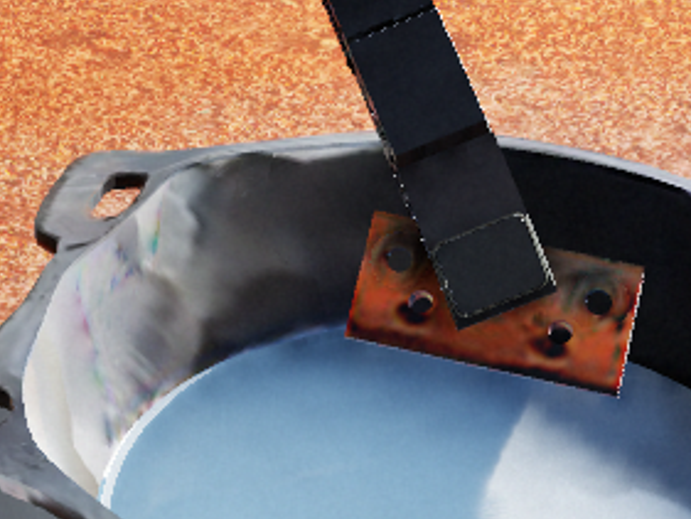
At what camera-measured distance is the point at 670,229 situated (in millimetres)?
698

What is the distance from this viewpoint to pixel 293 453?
2.200 ft

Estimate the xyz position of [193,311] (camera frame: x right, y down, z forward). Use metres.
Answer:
(-0.046, 0.016, 0.700)

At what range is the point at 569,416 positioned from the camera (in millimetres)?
689

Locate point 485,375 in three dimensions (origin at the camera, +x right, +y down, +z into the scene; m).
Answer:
(0.043, 0.035, 0.708)

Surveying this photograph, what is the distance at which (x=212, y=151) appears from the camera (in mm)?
701

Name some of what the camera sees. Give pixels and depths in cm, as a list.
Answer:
- orange metal plate (377,320): 59.1 cm

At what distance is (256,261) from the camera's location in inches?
27.81

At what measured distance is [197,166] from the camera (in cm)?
69.4

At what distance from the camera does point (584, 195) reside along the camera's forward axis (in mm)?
706

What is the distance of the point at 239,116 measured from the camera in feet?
8.334
